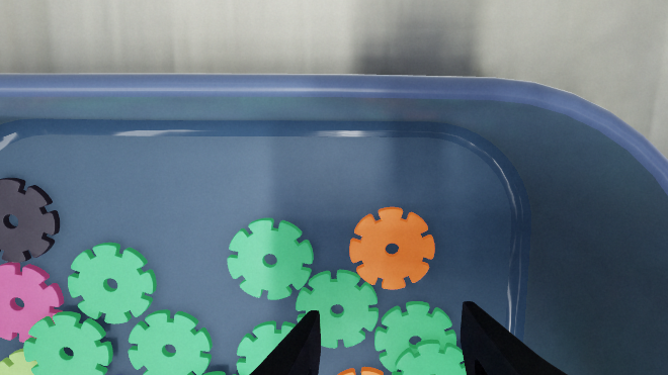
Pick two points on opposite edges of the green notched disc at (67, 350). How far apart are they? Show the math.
Physical span ≈ 3.1 cm
Opposite edges: (28, 334), (103, 365)
Apparent span = √((103 - 28)² + (365 - 334)²) = 81 px
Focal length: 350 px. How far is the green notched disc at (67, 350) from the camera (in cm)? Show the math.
Depth = focal length · physical span / apparent span = 350 · 3.1 / 81 = 13.4 cm
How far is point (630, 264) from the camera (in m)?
0.089
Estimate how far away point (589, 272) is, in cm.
10.4
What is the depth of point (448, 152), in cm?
13.2
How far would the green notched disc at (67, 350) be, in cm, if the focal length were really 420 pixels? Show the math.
Depth = focal length · physical span / apparent span = 420 · 3.1 / 81 = 16.1 cm
